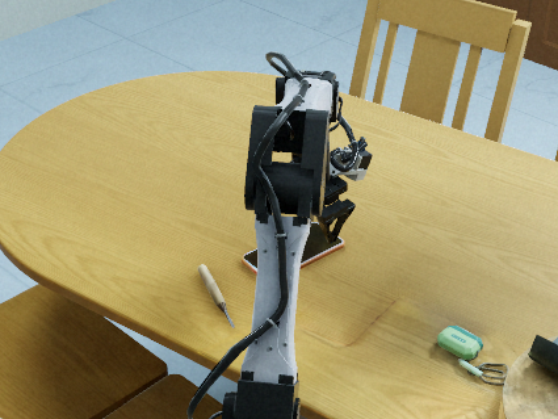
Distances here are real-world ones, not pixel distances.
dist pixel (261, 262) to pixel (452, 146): 0.86 m
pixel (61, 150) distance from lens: 1.93 m
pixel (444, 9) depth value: 2.17 m
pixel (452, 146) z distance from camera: 1.95 m
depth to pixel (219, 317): 1.54 m
